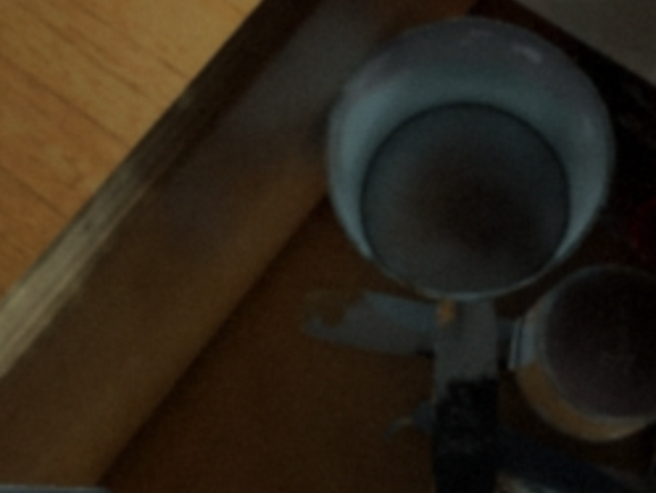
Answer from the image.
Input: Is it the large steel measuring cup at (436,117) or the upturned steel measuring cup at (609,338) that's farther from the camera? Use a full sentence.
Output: Comparing the large steel measuring cup at (436,117) with the upturned steel measuring cup at (609,338), the object at greater depth is the large steel measuring cup.
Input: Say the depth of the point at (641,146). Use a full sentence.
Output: The point at (641,146) appears at a camera distance of 23.8 cm.
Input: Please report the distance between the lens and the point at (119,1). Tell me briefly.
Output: The point at (119,1) sits 122.0 cm from the camera.
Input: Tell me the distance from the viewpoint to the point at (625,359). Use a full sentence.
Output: The estimated depth of the point at (625,359) from the camera is 18.9 cm.
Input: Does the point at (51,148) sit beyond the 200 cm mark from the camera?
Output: No.
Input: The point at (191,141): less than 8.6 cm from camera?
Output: No.
